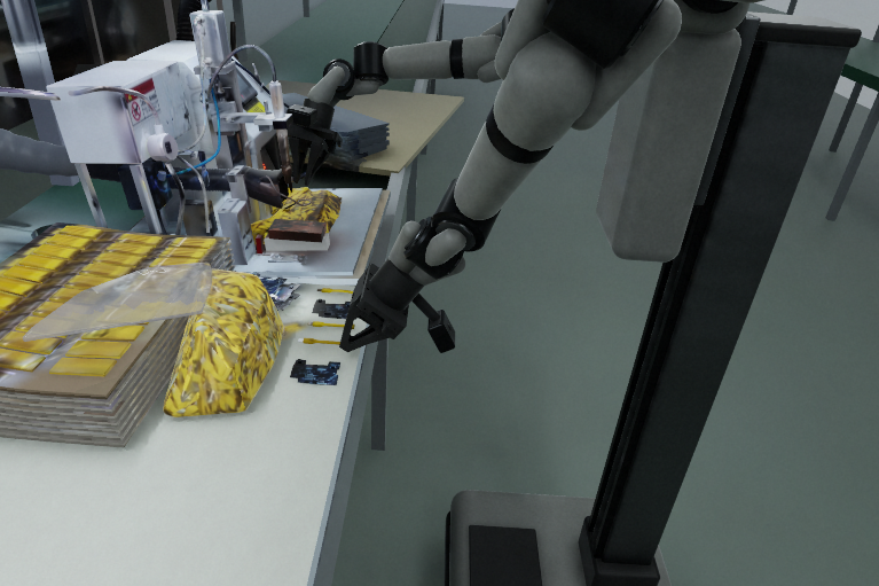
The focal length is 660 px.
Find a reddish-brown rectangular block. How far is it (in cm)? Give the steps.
Position in the image: (275, 232)
Opposite edges: (269, 228), (325, 232)
Apparent size = √((325 − 269)² + (232 − 228)²) = 56 px
Actual size ≈ 9.1 cm
Distance = focal length × actual size ÷ apparent size = 660 × 9.1 ÷ 56 = 107.2 cm
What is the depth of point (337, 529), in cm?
77.4
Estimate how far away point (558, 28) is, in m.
0.484
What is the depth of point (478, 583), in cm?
134.8
